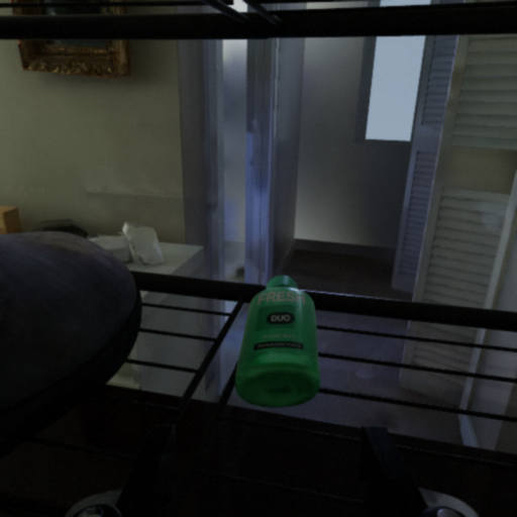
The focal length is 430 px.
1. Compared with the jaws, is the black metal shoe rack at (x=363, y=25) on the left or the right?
right
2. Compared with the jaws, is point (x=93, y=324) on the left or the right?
left
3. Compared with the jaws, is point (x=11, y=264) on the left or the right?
left
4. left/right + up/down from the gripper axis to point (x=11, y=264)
9.9 cm left, 5.1 cm up
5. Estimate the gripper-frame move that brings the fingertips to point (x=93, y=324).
7.8 cm left, 1.8 cm up, 6.2 cm forward
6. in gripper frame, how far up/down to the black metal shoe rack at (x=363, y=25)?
16.5 cm up
